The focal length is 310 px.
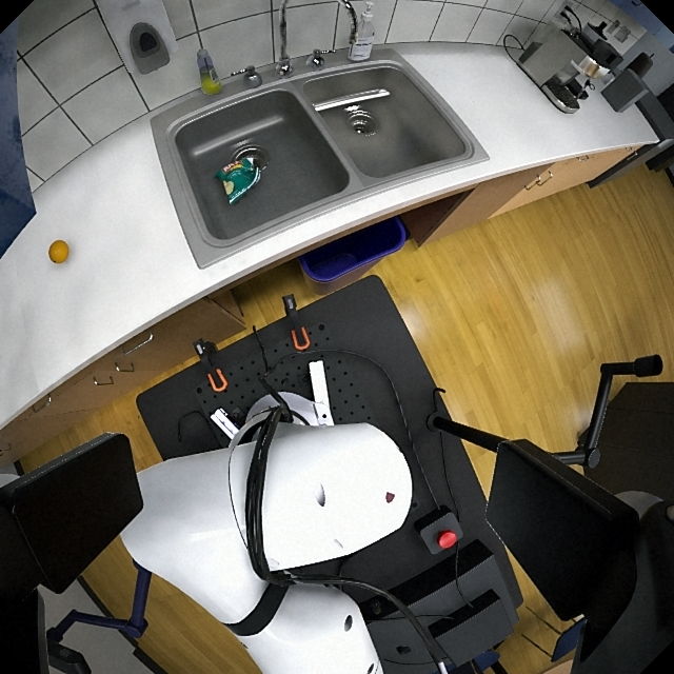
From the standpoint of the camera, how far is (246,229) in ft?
2.477

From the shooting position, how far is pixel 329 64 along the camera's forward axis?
699 mm

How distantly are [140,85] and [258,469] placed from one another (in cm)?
96.4

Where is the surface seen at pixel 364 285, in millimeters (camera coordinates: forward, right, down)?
(645, 58, -107)

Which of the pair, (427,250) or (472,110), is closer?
(472,110)

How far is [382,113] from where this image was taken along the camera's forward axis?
842 mm

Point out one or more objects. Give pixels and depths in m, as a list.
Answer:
- low cabinet door (490, 194): 1.050 m
- espresso machine (550, 54): 0.640 m
- wall-mounted dispenser (146, 52): 0.383 m

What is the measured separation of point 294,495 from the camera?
0.182 meters

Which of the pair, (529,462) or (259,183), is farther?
(259,183)

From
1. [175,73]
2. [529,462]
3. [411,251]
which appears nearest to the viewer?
[529,462]

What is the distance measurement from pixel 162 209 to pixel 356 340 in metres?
0.546

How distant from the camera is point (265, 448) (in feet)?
0.665

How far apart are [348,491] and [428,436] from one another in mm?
492

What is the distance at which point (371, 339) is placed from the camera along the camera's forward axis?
0.635 m

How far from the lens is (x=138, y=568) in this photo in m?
0.238

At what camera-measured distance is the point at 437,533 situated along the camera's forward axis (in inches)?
22.08

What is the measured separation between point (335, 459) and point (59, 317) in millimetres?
791

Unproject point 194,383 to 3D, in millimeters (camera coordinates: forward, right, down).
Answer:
(592, -294, 96)
